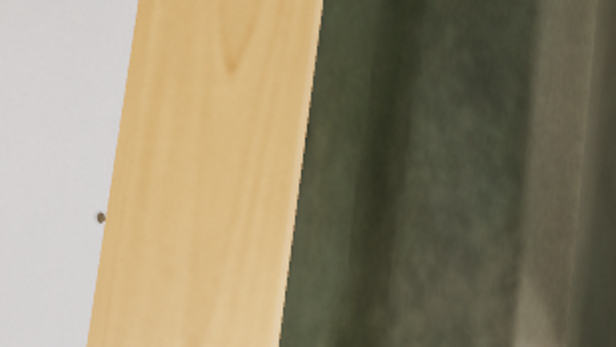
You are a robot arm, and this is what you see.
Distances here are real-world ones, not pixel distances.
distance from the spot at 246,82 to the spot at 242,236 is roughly 2 inches
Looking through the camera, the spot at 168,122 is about 19 inches away.
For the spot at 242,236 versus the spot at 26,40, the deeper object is the spot at 242,236.
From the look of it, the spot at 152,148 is 19 inches from the camera.
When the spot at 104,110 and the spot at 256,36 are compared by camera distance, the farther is the spot at 256,36.
